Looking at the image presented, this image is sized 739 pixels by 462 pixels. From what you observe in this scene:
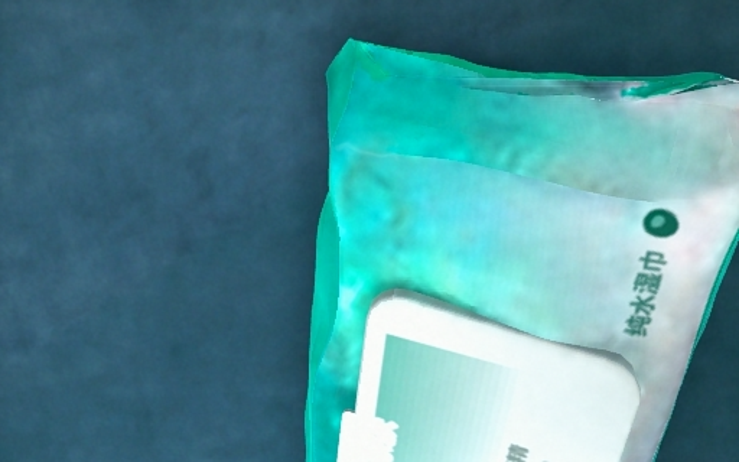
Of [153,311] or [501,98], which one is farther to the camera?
[153,311]

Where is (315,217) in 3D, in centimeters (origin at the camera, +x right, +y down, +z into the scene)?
(-1.6, -0.4, 21.9)

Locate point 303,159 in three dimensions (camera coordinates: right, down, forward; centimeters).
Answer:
(-1.9, -2.0, 21.2)

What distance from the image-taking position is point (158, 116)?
0.214m

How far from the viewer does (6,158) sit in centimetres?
22.8

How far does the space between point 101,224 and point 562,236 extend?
0.477 ft

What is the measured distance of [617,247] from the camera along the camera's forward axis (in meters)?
0.155

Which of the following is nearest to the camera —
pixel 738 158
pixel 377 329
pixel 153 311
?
pixel 738 158

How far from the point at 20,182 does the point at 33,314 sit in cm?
4.8

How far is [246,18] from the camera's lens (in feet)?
0.648

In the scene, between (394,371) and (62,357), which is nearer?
(394,371)

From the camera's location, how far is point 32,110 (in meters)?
0.220

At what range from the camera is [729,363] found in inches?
8.50

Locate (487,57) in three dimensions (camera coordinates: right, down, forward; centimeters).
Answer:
(3.0, -4.5, 19.1)

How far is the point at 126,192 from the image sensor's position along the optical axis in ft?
0.743

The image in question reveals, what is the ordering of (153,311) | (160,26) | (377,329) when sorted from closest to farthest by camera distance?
(377,329) < (160,26) < (153,311)

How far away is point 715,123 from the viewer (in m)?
0.152

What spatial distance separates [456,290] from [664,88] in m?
0.062

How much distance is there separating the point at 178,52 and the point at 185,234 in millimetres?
56

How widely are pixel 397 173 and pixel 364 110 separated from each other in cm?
1.7

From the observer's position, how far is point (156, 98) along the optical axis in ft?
0.694

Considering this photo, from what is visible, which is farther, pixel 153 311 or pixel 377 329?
pixel 153 311

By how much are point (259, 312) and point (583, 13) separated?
130mm
